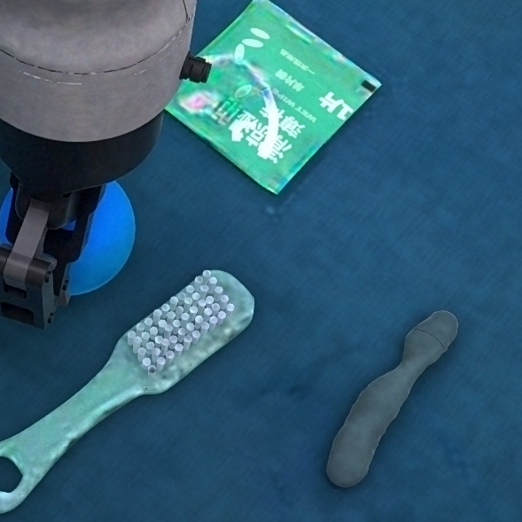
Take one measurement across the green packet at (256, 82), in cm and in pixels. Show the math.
Real size ≈ 8.7 cm
Endpoints: (208, 44), (328, 139)
Apparent size = sqrt((328 - 208)^2 + (139 - 44)^2) = 153 px
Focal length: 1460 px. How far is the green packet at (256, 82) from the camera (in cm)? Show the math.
Distance from the camera = focal length * real size / apparent size = 1460 * 8.7 / 153 = 83.0 cm
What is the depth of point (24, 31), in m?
0.502
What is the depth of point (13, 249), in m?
0.603
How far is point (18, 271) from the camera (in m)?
0.600
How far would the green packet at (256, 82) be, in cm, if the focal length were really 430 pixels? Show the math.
Distance from the camera = focal length * real size / apparent size = 430 * 8.7 / 153 = 24.5 cm
